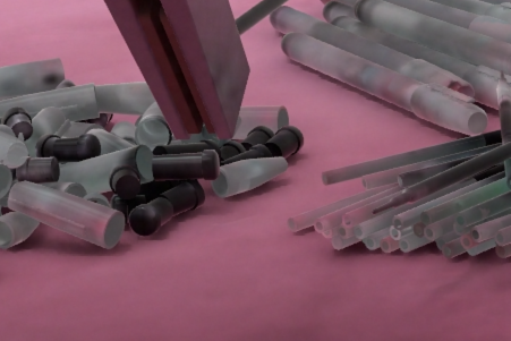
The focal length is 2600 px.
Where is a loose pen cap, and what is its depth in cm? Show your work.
Pixel: (68, 207)
Endpoints: (10, 192), (122, 233)
Apparent size = √((122 − 10)² + (233 − 192)²) = 119 px
Actual size ≈ 3.3 cm
Depth = focal length × actual size / apparent size = 2600 × 3.3 / 119 = 72.1 cm
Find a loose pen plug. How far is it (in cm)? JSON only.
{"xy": [190, 198], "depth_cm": 72.2}
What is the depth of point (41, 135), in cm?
77.4
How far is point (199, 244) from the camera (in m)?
0.696
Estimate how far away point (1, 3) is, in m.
1.042
